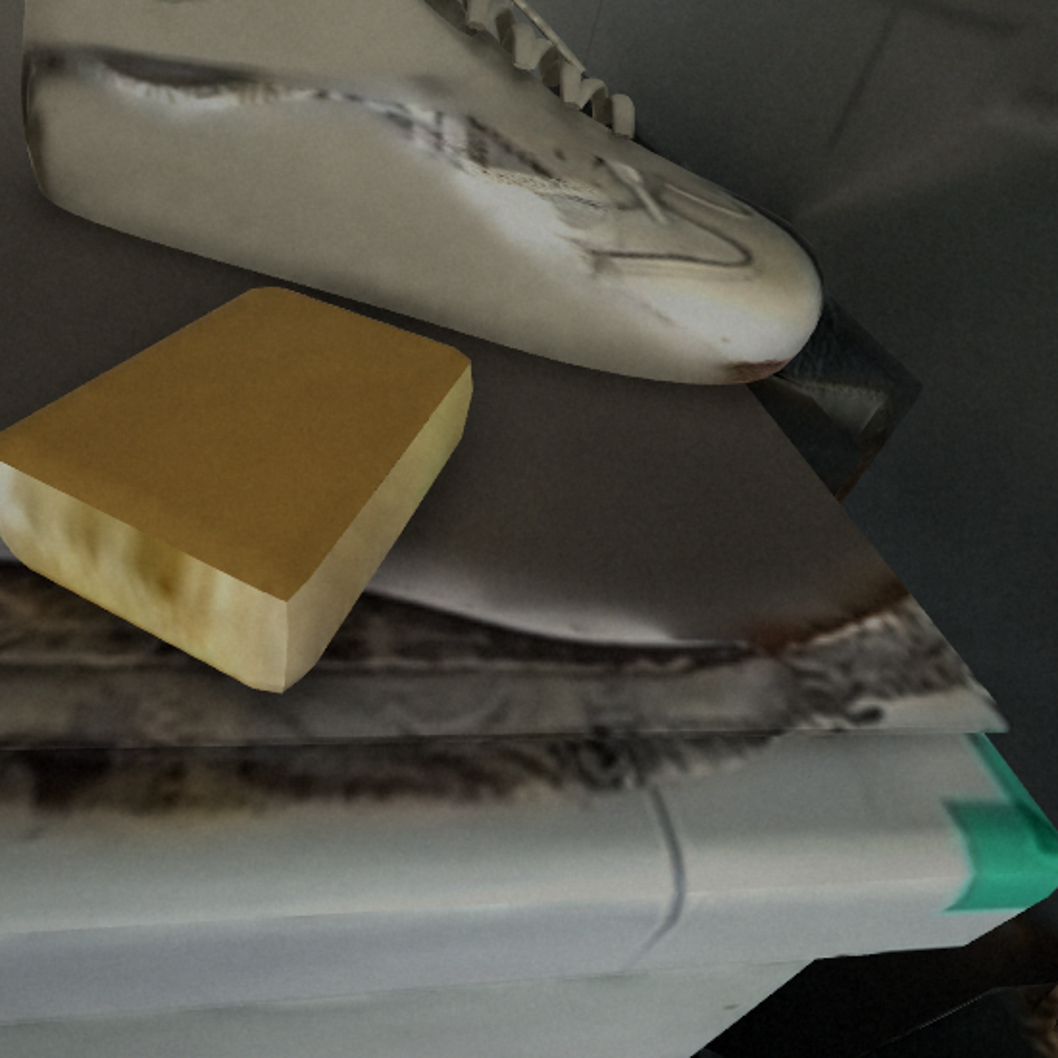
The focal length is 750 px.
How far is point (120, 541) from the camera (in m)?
0.102
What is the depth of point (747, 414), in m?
0.201
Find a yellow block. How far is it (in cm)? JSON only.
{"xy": [125, 501], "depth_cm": 10.2}
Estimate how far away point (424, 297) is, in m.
0.205
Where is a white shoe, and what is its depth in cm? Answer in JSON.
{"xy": [578, 227], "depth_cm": 19.2}
